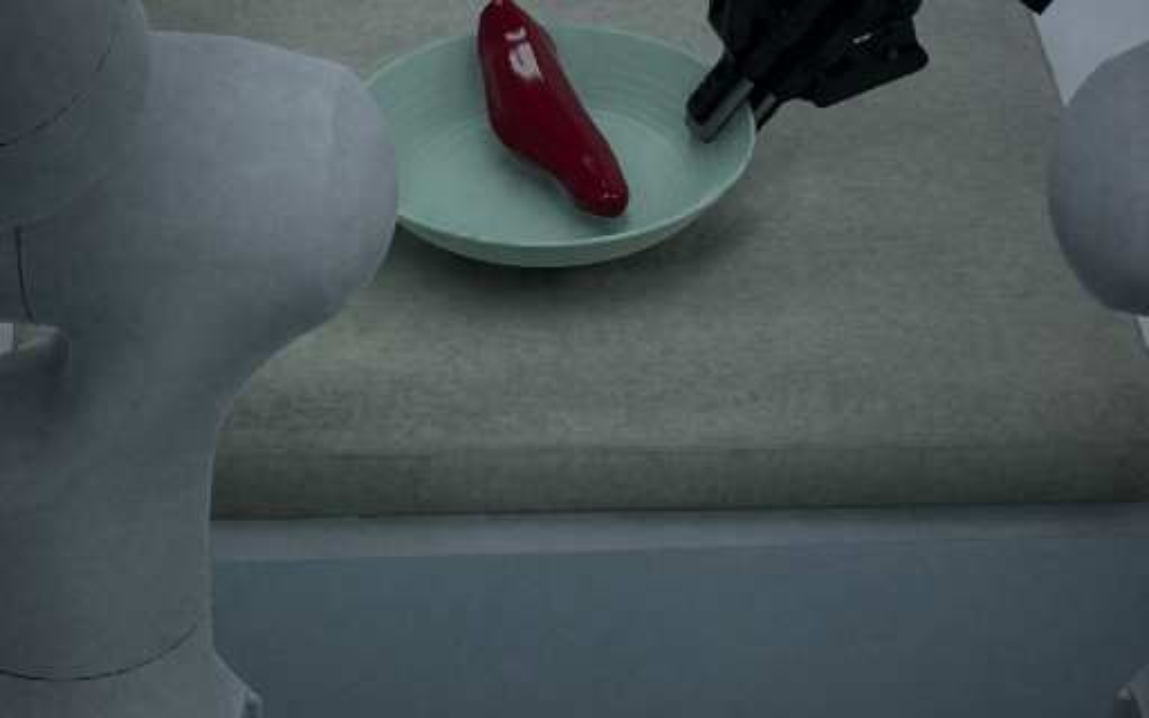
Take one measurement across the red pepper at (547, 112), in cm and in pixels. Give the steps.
Real span ≈ 4.3 cm
Endpoints: (498, 139), (578, 96)
Span in the image = √((578 - 498)² + (139 - 96)²) = 91 px
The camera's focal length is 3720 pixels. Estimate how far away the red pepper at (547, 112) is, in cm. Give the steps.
Distance = focal length · real span / span in the image = 3720 · 4.3 / 91 = 175.8 cm
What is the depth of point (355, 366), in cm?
165.8
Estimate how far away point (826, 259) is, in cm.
174.3
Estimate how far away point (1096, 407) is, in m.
1.659
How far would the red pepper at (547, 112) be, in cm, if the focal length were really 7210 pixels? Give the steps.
Distance = focal length · real span / span in the image = 7210 · 4.3 / 91 = 340.7 cm
